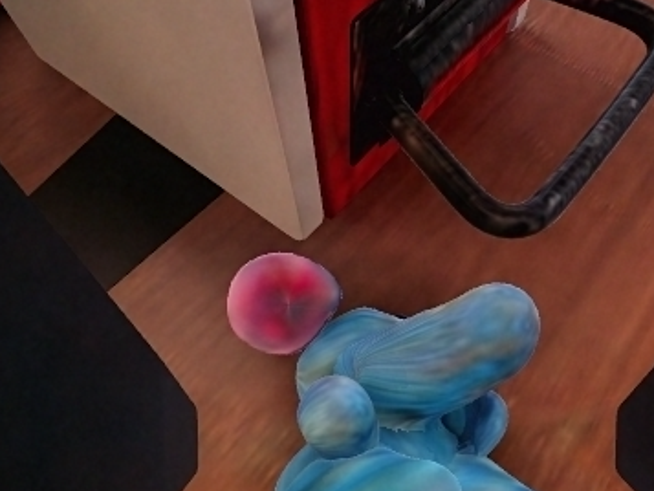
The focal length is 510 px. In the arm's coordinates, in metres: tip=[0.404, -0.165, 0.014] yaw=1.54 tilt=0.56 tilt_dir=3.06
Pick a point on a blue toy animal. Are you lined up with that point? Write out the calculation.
Blue toy animal: at (392, 403)
Spot straight below the gripper: (404, 443)
Gap right in the image ≈ -0.002 m
Gap up in the image ≈ 0.007 m
Image right, in the arm's axes = (cos(yaw), sin(yaw)) = (cos(1.54), sin(1.54)) = (0.031, 1.000)
Image up, in the arm's axes = (-sin(yaw), cos(yaw)) = (-1.000, 0.031)
Move = gap right × image right + gap up × image up = -0.002 × (0.031, 1.000) + 0.007 × (-1.000, 0.031) = (-0.007, -0.002) m
Target = tip + move = (0.404, -0.165) + (-0.007, -0.002) = (0.397, -0.167) m
Distance to move = √((-0.007)² + (-0.002)²) = 0.007 m
Lined up (within 0.02 m)? 0.007 < 0.02, so yes
